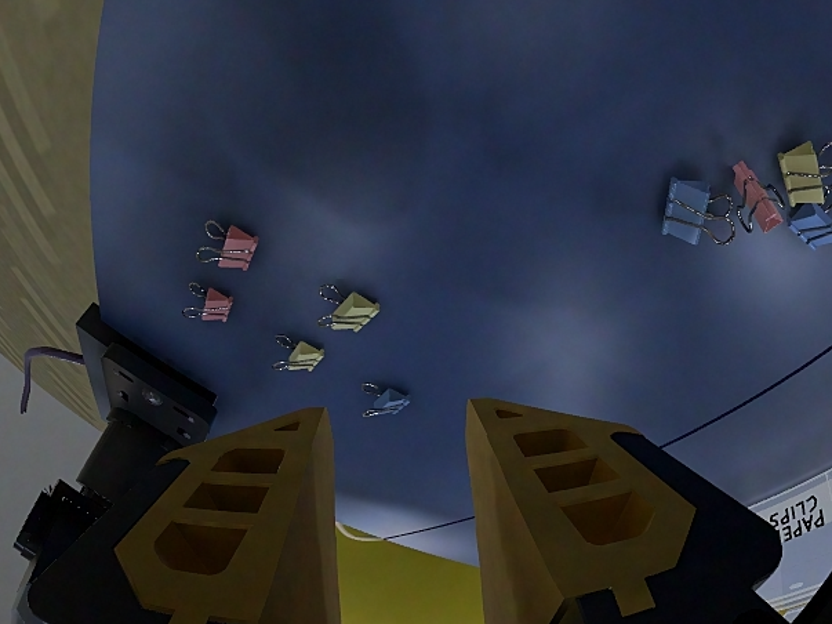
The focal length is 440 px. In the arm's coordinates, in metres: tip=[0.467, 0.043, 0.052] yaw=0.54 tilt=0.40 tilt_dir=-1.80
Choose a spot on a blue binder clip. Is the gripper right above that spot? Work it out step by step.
Blue binder clip: at (687, 221)
Where the gripper would land: (436, 277)
Gap right in the image ≈ 0.061 m
Gap up in the image ≈ 0.034 m
Image right, in the arm's axes = (cos(yaw), sin(yaw)) = (cos(0.54), sin(0.54)) = (0.858, 0.514)
Image up, in the arm's axes = (-sin(yaw), cos(yaw)) = (-0.514, 0.858)
Move = gap right × image right + gap up × image up = 0.061 × (0.858, 0.514) + 0.034 × (-0.514, 0.858) = (0.035, 0.061) m
Target = tip + move = (0.467, 0.043) + (0.035, 0.061) = (0.502, 0.104) m
Distance to move = √(0.035² + 0.061²) = 0.070 m
Lined up (within 0.02 m)? 0.070 ≥ 0.02, so no
